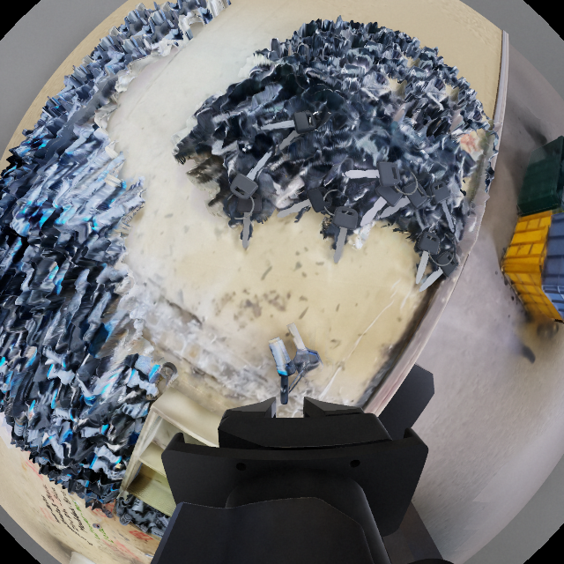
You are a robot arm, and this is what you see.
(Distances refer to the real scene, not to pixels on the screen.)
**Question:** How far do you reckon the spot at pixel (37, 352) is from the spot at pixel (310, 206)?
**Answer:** 12.5 inches

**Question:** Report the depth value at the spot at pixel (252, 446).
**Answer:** 3.4 inches

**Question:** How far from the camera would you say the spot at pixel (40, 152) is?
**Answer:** 7.4 inches

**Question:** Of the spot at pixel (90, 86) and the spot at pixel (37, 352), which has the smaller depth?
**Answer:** the spot at pixel (37, 352)

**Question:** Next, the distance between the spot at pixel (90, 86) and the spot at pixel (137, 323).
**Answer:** 13.2 inches

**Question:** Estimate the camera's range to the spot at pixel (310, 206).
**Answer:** 8.5 inches

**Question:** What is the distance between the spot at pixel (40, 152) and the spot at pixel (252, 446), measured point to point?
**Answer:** 15.1 inches

